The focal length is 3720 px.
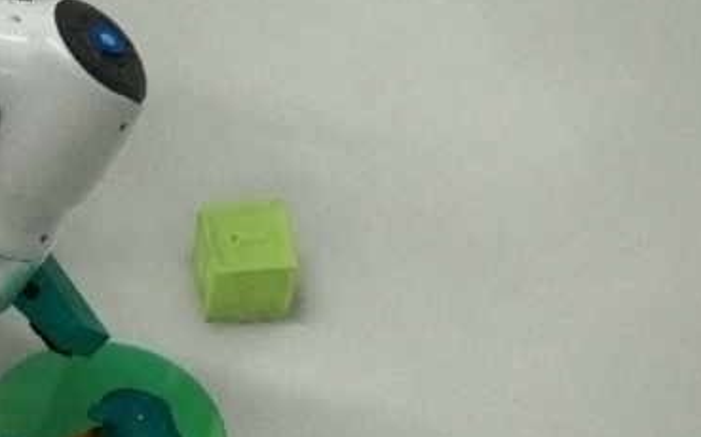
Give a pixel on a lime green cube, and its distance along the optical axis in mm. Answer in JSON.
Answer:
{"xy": [230, 255], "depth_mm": 2320}

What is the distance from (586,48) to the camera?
2532 millimetres

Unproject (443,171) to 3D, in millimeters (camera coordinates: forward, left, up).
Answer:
(2451, -61, 31)

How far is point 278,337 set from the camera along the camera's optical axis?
235.2 centimetres

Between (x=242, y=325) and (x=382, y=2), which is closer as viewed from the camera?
(x=242, y=325)

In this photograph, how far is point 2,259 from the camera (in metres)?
2.080

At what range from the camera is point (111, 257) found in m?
2.373

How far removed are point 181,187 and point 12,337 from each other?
0.165m

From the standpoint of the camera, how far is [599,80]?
2.516 meters

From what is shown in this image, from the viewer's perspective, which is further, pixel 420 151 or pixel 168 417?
pixel 420 151

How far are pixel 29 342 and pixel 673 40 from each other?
1.695 ft

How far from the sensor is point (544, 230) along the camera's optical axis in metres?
2.432

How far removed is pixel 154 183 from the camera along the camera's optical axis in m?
2.414

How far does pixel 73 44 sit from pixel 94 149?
0.060 meters

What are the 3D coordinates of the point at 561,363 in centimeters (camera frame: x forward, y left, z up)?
(236.8, -13.4, -9.3)

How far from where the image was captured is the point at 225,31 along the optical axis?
2500 mm

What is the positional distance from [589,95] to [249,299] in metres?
0.311
